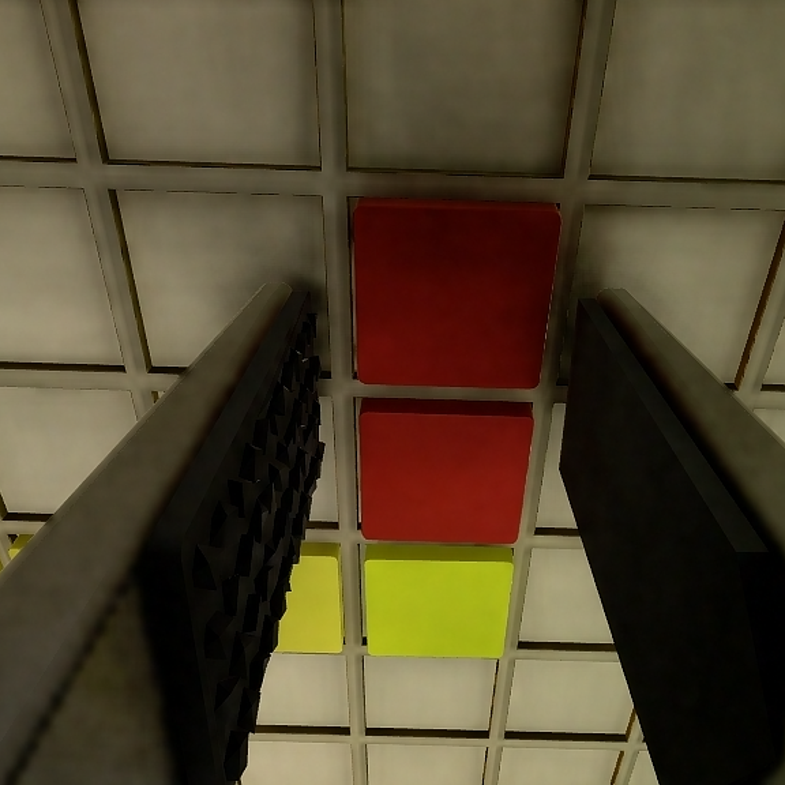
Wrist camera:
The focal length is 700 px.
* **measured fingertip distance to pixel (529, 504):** 0.03 metres
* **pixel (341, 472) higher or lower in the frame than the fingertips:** lower
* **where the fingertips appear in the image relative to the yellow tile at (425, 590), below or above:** above
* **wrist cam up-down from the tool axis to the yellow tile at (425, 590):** down 0.04 metres
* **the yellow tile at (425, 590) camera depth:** 0.12 metres
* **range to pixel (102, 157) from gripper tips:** 0.05 metres
